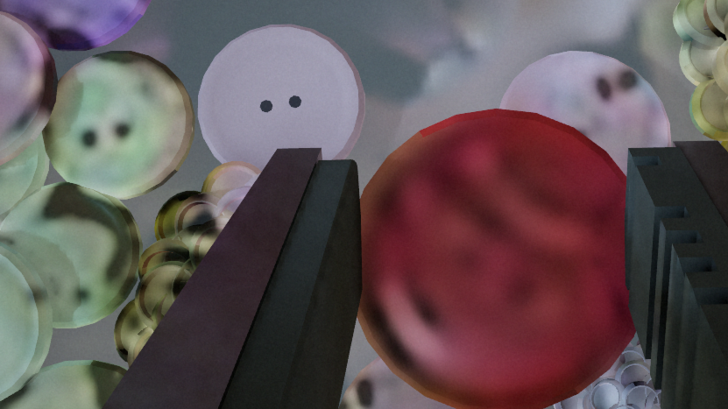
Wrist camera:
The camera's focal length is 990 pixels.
How far across, left or right, is the loose button at (149, 111) from the jaws?
Answer:
left by 1.8 inches
With 1 inch more along my pointing direction, would I still be short of the loose button at (149, 111)?
Answer:
yes
